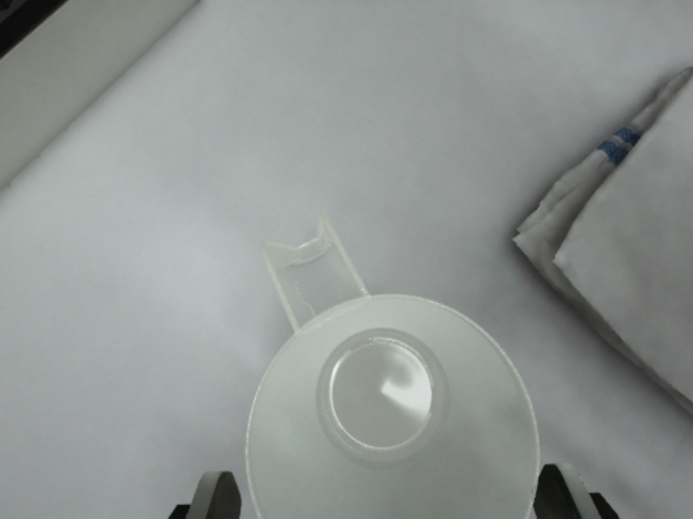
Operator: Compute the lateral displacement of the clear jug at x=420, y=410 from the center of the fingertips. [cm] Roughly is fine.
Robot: 2 centimeters to the right
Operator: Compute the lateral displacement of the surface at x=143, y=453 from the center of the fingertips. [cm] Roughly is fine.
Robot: 12 centimeters to the left
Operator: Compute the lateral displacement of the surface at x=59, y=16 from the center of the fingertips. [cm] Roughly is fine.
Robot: 16 centimeters to the left
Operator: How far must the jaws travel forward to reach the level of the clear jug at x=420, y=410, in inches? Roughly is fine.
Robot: 2 inches
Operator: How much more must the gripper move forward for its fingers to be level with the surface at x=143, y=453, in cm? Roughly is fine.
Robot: 3 centimeters
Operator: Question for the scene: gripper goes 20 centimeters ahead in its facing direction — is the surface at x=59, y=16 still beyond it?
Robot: No
